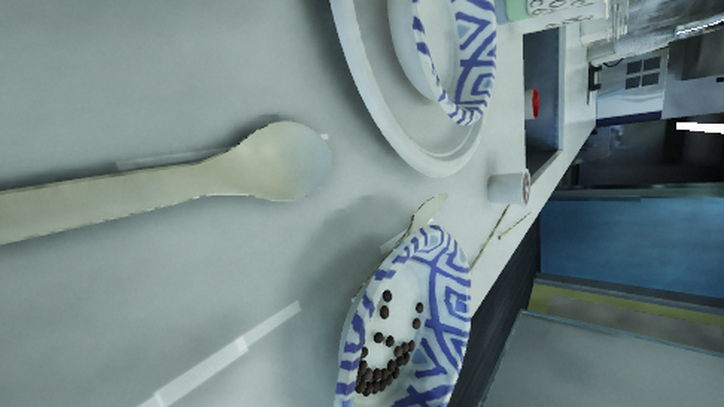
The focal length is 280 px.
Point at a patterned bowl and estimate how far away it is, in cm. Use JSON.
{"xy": [443, 261], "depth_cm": 22.0}
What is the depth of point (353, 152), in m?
0.177
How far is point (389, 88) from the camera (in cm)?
19.9
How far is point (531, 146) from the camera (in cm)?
102.9
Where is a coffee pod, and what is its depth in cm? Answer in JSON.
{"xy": [507, 184], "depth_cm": 35.4}
